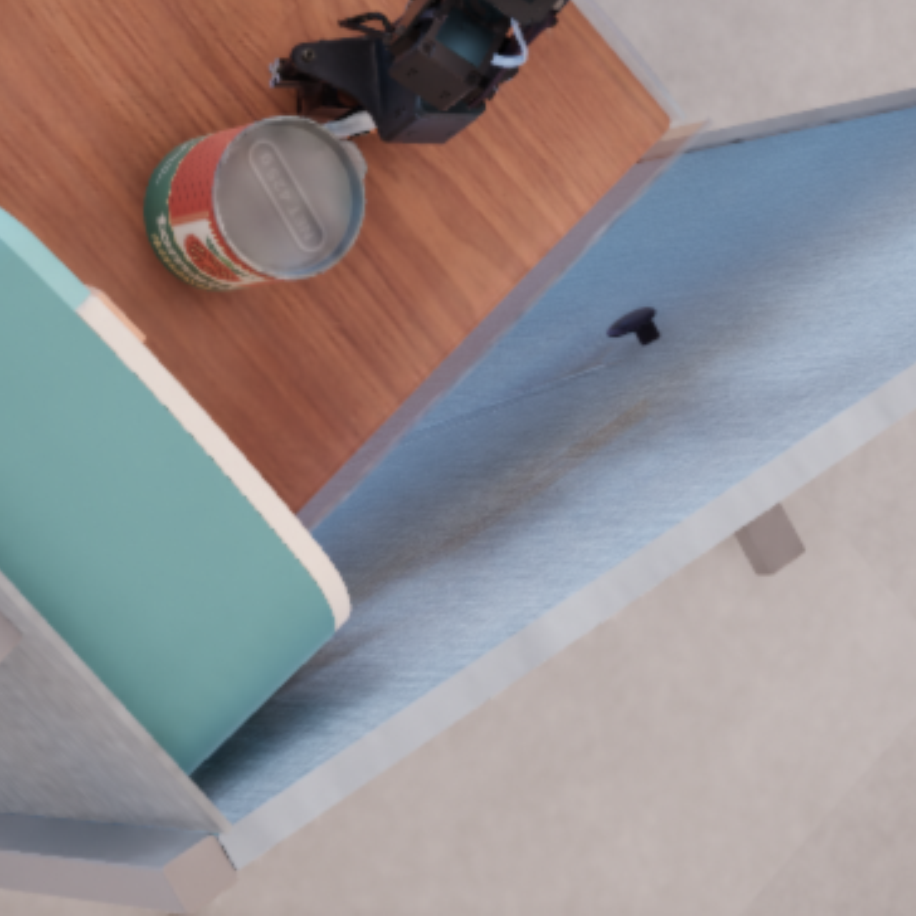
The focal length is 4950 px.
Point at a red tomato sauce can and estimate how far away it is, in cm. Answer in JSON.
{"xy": [200, 217], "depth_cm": 198.0}
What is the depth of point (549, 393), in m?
2.290
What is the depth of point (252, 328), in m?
2.054
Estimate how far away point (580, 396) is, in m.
2.247
